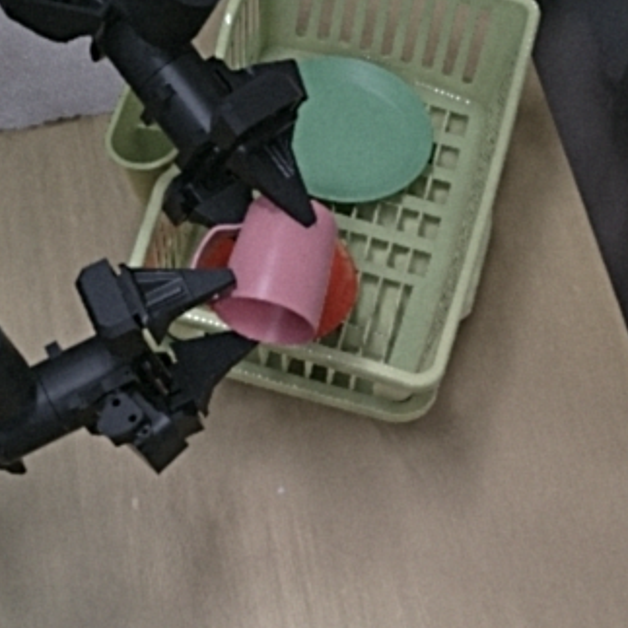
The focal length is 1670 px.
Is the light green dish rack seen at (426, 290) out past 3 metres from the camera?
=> nope
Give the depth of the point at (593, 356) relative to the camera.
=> 1.62 metres
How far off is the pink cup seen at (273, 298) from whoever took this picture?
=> 1.18 metres
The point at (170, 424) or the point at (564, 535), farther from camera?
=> the point at (564, 535)
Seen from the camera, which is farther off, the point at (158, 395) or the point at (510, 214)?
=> the point at (510, 214)
